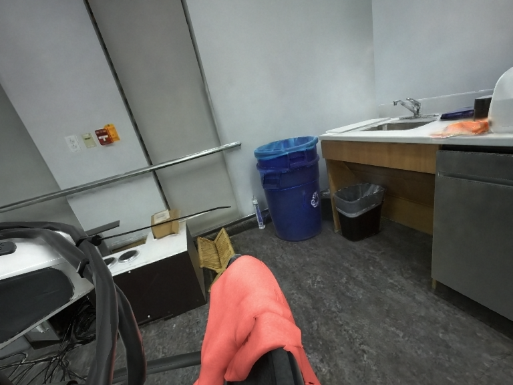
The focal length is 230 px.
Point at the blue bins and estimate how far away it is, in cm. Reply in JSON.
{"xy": [292, 199], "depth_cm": 185.0}
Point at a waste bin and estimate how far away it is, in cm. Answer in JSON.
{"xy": [361, 214], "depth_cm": 176.1}
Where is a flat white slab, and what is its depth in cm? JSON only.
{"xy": [349, 127], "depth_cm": 174.4}
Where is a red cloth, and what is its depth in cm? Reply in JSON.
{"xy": [235, 313], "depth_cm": 24.9}
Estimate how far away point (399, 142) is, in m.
1.158
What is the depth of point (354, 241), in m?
1.841
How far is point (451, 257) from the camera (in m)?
1.085
